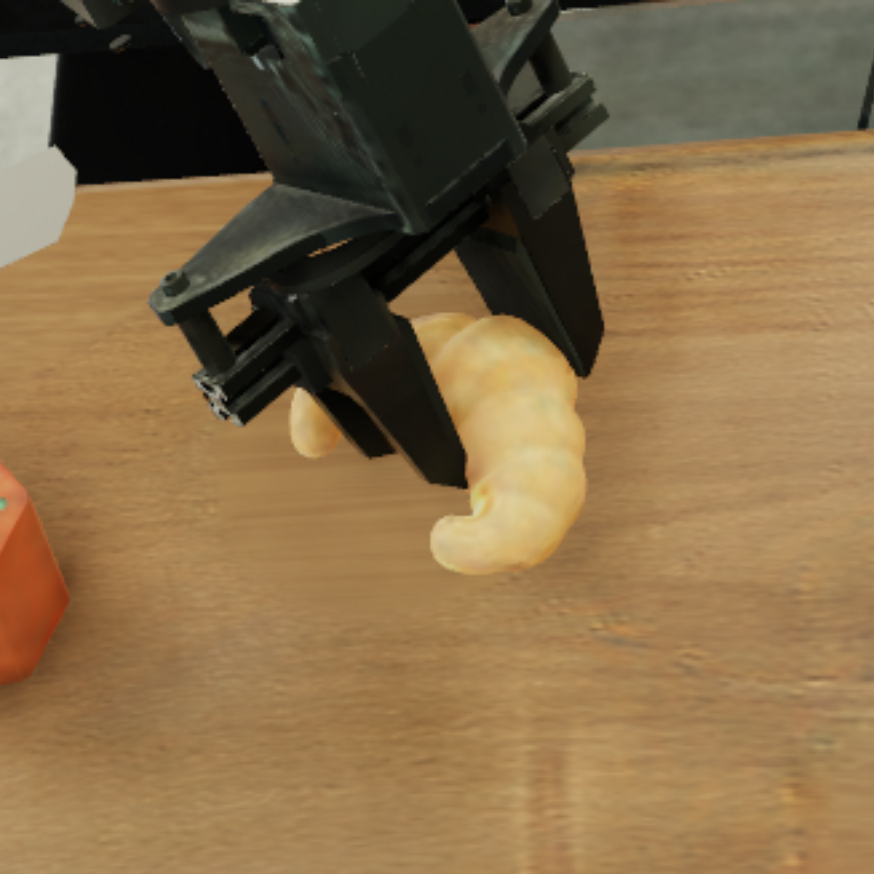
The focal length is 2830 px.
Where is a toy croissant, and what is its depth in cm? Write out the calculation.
Position in the image: (490, 356)
Endpoints: (493, 315), (514, 571)
Apparent span = √((514 - 493)² + (571 - 315)²) = 257 px
True span ≈ 5.3 cm
Distance = focal length · true span / apparent span = 2830 · 5.3 / 257 = 58.4 cm
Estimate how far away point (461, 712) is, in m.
0.594
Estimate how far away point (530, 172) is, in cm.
54.1
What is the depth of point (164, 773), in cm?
59.2
